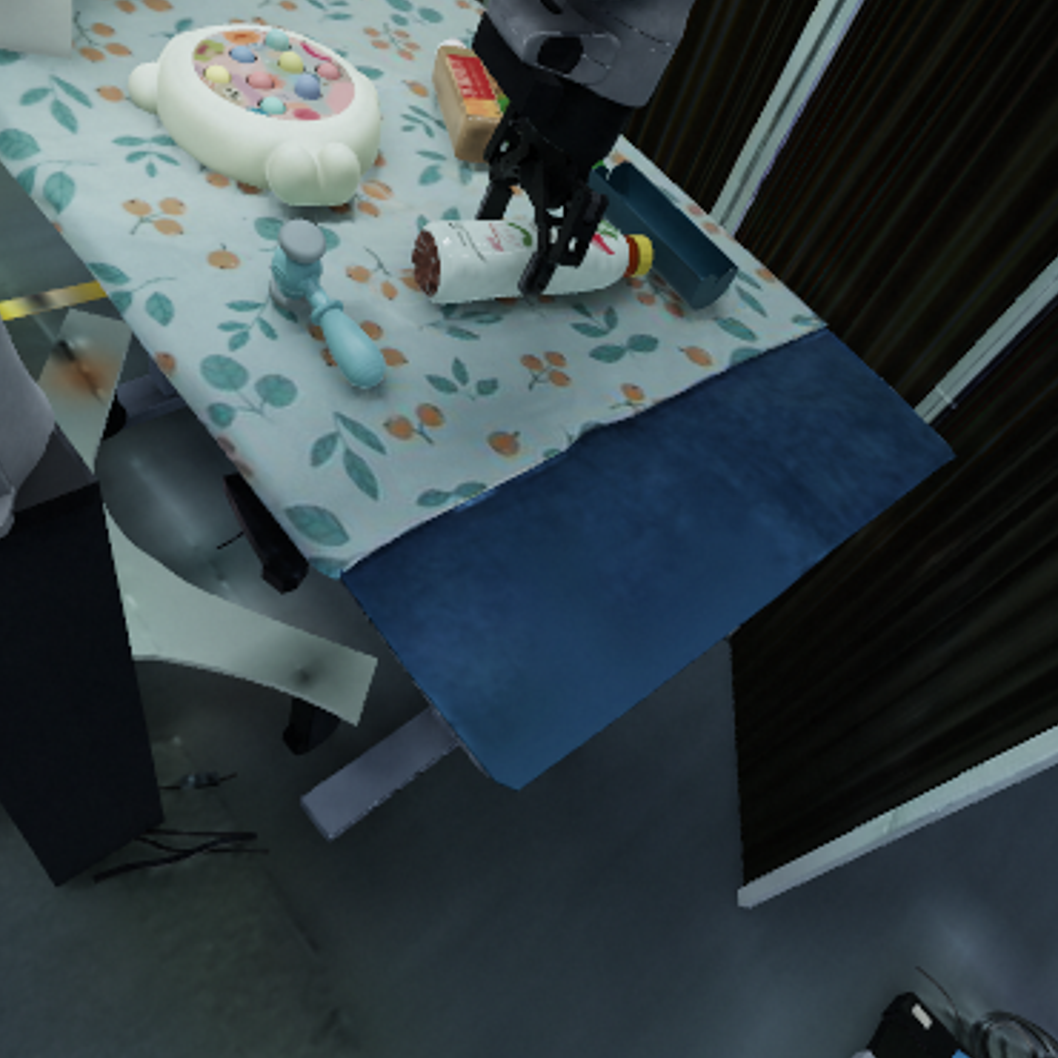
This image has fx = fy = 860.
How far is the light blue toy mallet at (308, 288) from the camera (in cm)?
60.0
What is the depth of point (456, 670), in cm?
56.0
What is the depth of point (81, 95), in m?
0.755
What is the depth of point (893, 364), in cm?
117.1
